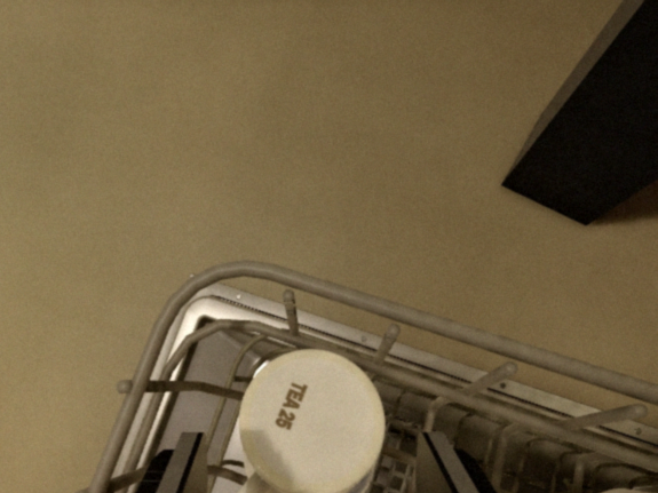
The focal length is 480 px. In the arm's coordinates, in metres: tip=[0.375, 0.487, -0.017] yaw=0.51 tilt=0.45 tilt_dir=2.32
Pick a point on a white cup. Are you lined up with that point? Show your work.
White cup: pixel (329, 435)
Spot straight below the gripper: (317, 447)
Gap right in the picture ≈ 0.005 m
Gap up in the picture ≈ 0.004 m
Picture right, in the arm's axes = (cos(yaw), sin(yaw)) = (cos(0.51), sin(0.51)) = (0.873, 0.488)
Picture up, in the arm's axes = (-sin(yaw), cos(yaw)) = (-0.488, 0.873)
Move = gap right · picture right + gap up · picture up = 0.005 · (0.873, 0.488) + 0.004 · (-0.488, 0.873) = (0.002, 0.006) m
Goal = tip + move = (0.375, 0.487) + (0.002, 0.006) = (0.377, 0.493) m
Length of the move = √(0.002² + 0.006²) = 0.006 m
Lined up (within 0.02 m)? 0.006 < 0.02, so yes
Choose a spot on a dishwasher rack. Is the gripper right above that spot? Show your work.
Dishwasher rack: pixel (296, 281)
Spot straight below the gripper: (317, 447)
Gap right in the picture ≈ -0.004 m
Gap up in the picture ≈ 0.056 m
Picture right, in the arm's axes = (cos(yaw), sin(yaw)) = (cos(0.51), sin(0.51)) = (0.873, 0.488)
Picture up, in the arm's axes = (-sin(yaw), cos(yaw)) = (-0.488, 0.873)
Move = gap right · picture right + gap up · picture up = -0.004 · (0.873, 0.488) + 0.056 · (-0.488, 0.873) = (-0.031, 0.047) m
Goal = tip + move = (0.375, 0.487) + (-0.031, 0.047) = (0.344, 0.534) m
Length of the move = √((-0.031)² + 0.047²) = 0.056 m
Lined up (within 0.02 m)? 0.056 ≥ 0.02, so no
